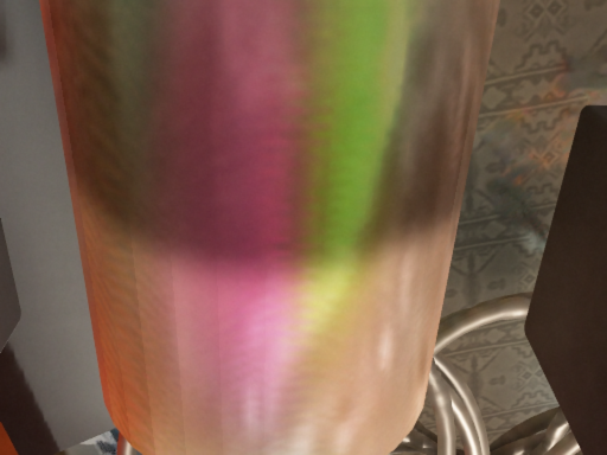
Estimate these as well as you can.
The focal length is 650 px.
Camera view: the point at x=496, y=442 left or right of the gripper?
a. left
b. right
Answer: b. right
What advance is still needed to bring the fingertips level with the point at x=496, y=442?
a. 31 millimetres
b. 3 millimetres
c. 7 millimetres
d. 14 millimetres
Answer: a. 31 millimetres
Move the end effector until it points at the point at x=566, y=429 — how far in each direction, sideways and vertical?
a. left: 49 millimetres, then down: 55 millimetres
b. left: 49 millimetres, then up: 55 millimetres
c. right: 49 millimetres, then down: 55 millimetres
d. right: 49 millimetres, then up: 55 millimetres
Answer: c. right: 49 millimetres, then down: 55 millimetres
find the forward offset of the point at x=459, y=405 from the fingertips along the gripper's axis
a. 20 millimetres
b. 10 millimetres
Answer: a. 20 millimetres
